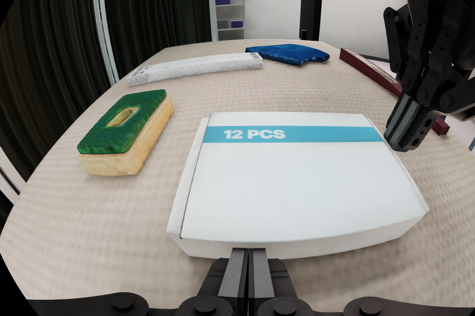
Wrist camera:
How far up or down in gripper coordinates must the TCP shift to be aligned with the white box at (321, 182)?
The gripper's vertical error to the white box at (321, 182), expressed in its own frame, is 3.7 cm up.
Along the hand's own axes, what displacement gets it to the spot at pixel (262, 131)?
The hand-frame displacement from the fingertips to the spot at pixel (262, 131) is 0.7 cm right, 6.8 cm up and 4.8 cm forward.
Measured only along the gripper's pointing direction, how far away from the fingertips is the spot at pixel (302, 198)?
1.3 cm from the fingertips.
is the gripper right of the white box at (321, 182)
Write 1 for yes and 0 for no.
0
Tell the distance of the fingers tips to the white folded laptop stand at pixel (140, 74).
36.2 cm in a straight line.
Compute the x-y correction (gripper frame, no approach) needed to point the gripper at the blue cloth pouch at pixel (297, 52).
The sideways and vertical offset from the gripper's axis to the blue cloth pouch at pixel (297, 52) is 9.3 cm right and 27.4 cm up.
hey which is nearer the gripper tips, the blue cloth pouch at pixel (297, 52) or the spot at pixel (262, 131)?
It's the spot at pixel (262, 131).
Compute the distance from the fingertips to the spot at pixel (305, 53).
About 40.3 cm.
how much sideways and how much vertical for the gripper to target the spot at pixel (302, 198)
2.4 cm right and 3.0 cm up, then it's aligned.
